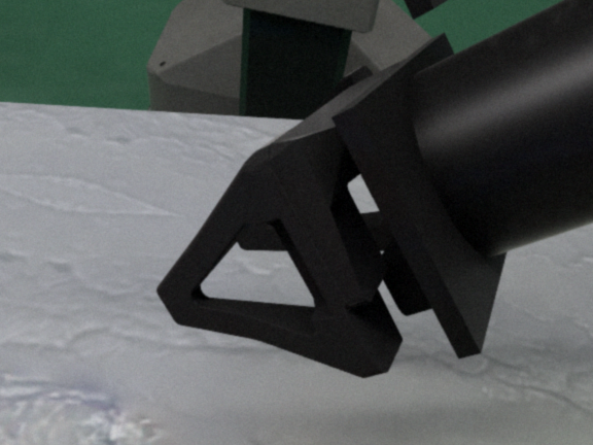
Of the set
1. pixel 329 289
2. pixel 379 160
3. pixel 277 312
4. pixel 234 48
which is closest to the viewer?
pixel 379 160

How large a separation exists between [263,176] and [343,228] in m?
0.024

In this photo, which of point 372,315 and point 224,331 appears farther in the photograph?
point 224,331

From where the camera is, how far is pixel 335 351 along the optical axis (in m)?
0.181

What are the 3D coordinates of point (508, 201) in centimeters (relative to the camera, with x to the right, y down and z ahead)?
(5.2, -0.5, 16.3)

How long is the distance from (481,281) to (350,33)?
2.031 feet

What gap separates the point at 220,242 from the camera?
0.191m

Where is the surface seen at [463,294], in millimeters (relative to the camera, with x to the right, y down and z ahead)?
(40, 17, 160)

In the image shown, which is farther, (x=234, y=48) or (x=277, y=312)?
(x=234, y=48)

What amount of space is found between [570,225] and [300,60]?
643mm

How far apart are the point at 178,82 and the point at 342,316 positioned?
92.4cm

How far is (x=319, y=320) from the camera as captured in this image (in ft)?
0.584

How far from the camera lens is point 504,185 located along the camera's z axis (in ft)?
0.529

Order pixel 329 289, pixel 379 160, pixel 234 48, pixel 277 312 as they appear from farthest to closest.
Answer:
1. pixel 234 48
2. pixel 277 312
3. pixel 329 289
4. pixel 379 160

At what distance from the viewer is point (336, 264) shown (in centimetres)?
16.6

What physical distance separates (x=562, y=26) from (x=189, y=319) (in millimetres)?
139

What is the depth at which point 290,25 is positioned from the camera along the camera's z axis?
74.6 cm

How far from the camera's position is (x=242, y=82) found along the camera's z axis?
2.727 ft

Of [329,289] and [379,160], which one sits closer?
[379,160]

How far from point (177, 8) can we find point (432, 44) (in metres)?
1.016

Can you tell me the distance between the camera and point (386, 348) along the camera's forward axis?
7.14 inches

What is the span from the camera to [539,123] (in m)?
0.153

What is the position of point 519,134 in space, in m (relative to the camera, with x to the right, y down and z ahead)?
(0.052, -0.021, 0.156)
